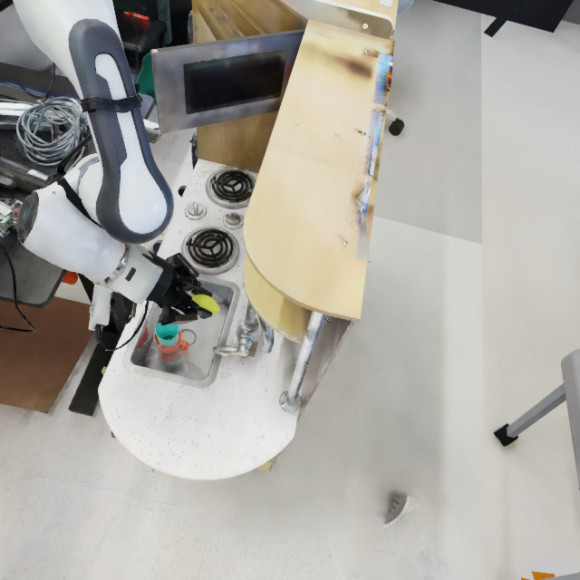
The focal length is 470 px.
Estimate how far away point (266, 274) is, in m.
0.58
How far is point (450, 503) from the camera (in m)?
1.42
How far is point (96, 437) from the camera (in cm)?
137.8
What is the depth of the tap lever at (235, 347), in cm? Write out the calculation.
Actual span ≈ 7.5 cm
Edges: (213, 347), (249, 347)
Span in the image = 249 − 213 = 36 px
Depth = focal length × actual span / span in the image = 470 × 7.5 / 36 = 97.9 cm
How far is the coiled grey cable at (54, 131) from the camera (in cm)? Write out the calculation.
Actual span ≈ 12.5 cm
Edges: (21, 144), (81, 121)
Span in the image = √((81 − 21)² + (144 − 121)²) = 64 px
Depth = focal length × actual span / span in the image = 470 × 12.5 / 64 = 91.8 cm
